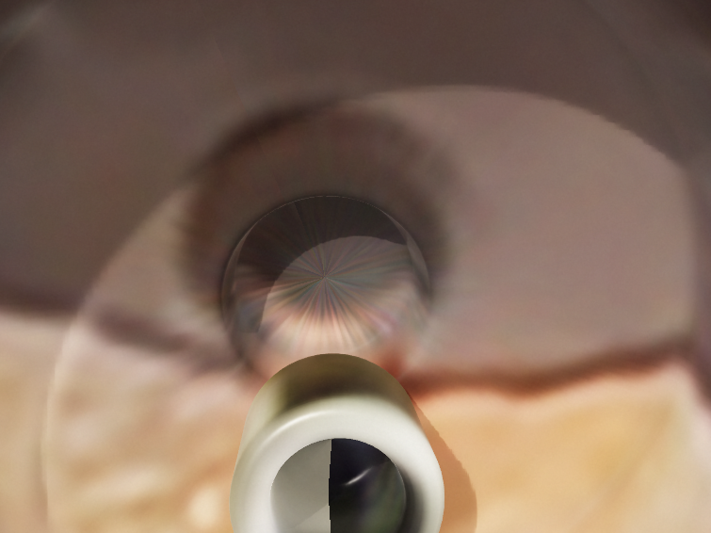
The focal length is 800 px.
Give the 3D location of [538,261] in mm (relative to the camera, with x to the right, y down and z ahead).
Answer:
(29, -1, 128)

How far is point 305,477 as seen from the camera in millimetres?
135

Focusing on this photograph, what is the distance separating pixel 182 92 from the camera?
116mm

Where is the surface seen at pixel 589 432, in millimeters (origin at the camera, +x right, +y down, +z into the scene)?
(40, 28, 136)

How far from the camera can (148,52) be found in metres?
0.113

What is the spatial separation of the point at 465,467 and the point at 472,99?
6.3cm

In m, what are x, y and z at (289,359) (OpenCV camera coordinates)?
(-0.012, 0.017, 0.146)

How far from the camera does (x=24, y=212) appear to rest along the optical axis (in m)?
0.118

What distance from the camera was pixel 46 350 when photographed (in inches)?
4.94

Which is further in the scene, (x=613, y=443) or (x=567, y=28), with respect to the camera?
(x=613, y=443)

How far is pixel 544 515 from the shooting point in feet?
0.459

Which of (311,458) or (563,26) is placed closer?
(563,26)

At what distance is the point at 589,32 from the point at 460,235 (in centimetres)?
3.6

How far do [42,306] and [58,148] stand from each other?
0.082 ft

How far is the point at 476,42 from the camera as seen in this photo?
0.379ft

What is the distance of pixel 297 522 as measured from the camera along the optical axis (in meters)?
0.120

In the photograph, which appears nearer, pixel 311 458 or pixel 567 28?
pixel 567 28

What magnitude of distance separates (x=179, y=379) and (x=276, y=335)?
0.86 inches

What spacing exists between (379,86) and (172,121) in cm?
3.1

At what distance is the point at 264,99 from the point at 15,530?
0.078 m

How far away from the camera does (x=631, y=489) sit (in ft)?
0.439
